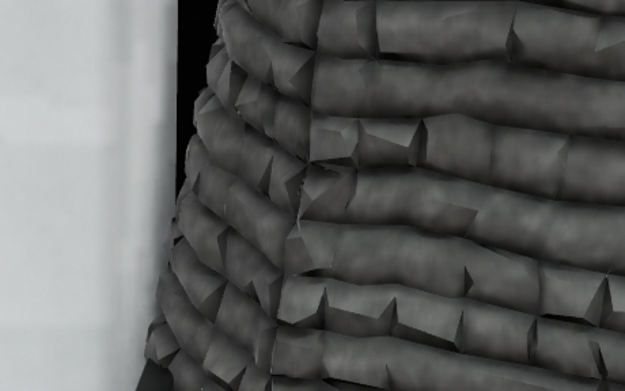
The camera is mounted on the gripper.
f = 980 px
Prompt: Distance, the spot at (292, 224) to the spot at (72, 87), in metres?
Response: 0.06 meters.

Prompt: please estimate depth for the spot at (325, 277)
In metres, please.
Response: 0.17 meters.

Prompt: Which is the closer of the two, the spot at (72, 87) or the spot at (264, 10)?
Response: The spot at (264, 10).

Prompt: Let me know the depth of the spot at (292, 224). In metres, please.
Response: 0.17 meters.

